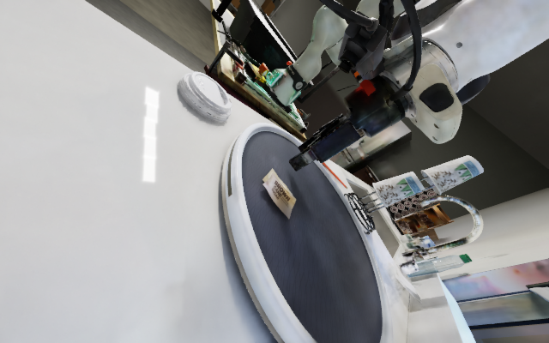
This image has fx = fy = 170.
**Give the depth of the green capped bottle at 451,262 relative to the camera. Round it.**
The distance from the camera to the green capped bottle at 451,262 comes out to 67 centimetres.

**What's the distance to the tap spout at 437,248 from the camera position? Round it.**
Looking through the camera, the tap spout at 437,248 is about 84 centimetres away.

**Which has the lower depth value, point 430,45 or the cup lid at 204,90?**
Point 430,45 and the cup lid at 204,90 differ in depth, and the closer of them is point 430,45.

